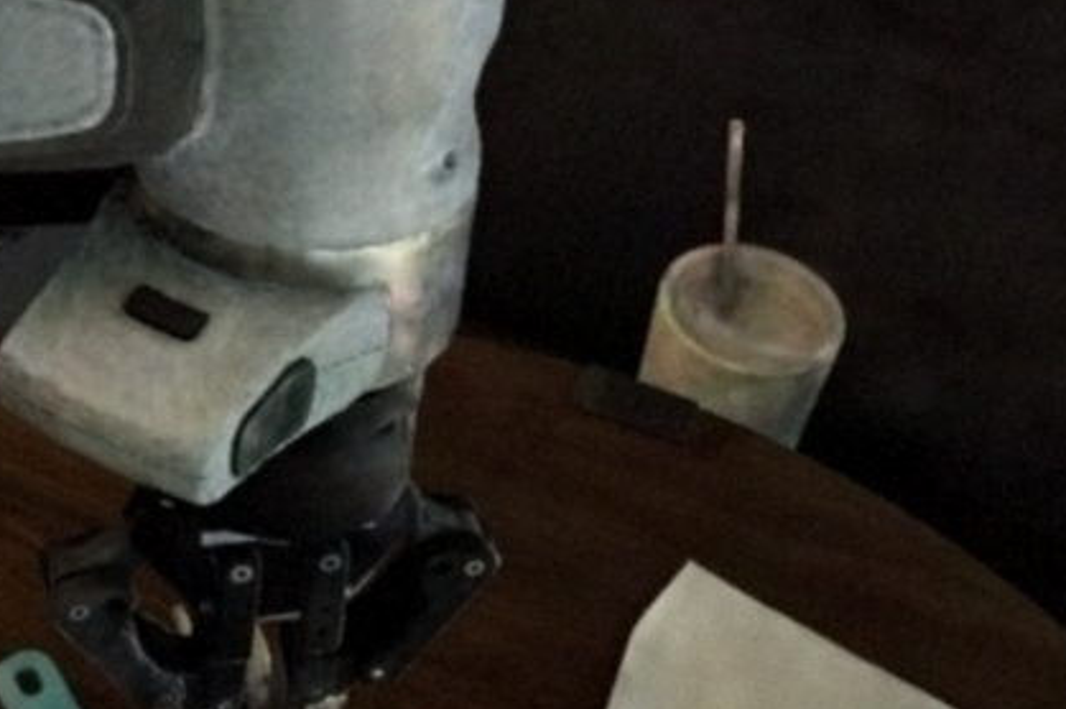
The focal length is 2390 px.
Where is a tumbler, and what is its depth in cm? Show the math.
Position in the image: (722, 337)
Opposite edges: (691, 251), (843, 318)
Size in the image = sqrt((843 - 691)^2 + (318 - 251)^2) = 166 px
Physical size ≈ 12.1 cm
Distance = focal length * physical size / size in the image = 2390 * 12.1 / 166 = 174.2 cm
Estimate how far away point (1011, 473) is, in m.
1.945
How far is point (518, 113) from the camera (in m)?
1.924
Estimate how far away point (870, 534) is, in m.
0.971
